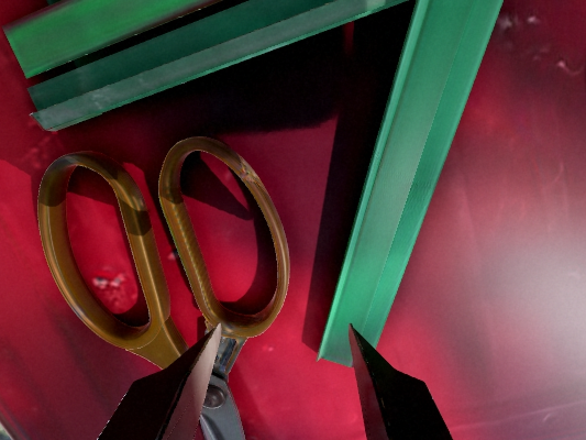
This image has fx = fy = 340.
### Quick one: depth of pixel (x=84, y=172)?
0.147 m.

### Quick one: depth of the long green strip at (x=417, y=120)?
0.125 m.

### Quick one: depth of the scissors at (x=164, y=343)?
0.157 m.

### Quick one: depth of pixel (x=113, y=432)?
0.063 m.

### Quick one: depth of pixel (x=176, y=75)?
0.124 m.

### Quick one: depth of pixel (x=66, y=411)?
0.187 m.

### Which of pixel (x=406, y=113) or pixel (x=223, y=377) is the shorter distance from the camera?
Pixel (x=406, y=113).

